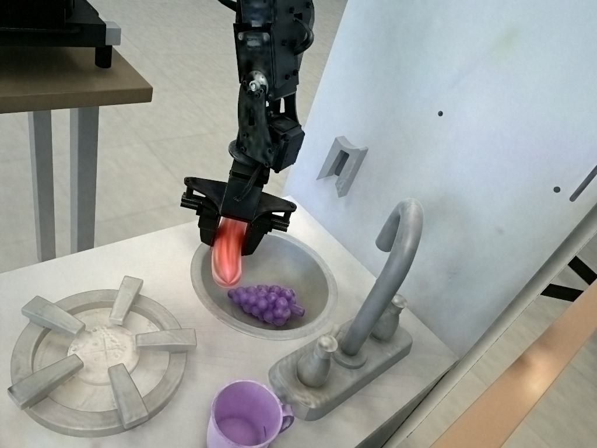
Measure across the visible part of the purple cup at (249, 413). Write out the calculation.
True size ≈ 6.0 cm
Edges: (211, 413), (293, 413)
Size in pixels = 293 − 211 = 82 px
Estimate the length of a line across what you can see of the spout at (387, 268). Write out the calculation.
True size ≈ 14.2 cm
Edges: (361, 348), (412, 198)
Size in pixels = √((412 − 361)² + (348 − 198)²) = 158 px
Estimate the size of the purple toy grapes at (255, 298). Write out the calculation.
True size ≈ 9.0 cm
Edges: (228, 290), (304, 313)
Size in pixels = √((304 − 228)² + (313 − 290)²) = 79 px
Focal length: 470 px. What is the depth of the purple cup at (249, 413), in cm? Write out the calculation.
Depth = focal length × true size / size in pixels = 470 × 6.0 / 82 = 34.4 cm
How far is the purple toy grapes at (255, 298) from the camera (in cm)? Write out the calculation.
Depth = focal length × true size / size in pixels = 470 × 9.0 / 79 = 53.5 cm
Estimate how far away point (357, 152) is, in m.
0.514
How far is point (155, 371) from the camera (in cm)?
38.4
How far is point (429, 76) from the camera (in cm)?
44.5
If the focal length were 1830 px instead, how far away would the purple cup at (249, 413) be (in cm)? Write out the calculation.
Depth = focal length × true size / size in pixels = 1830 × 6.0 / 82 = 133.9 cm
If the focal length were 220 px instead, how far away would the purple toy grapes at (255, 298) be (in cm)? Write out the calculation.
Depth = focal length × true size / size in pixels = 220 × 9.0 / 79 = 25.1 cm
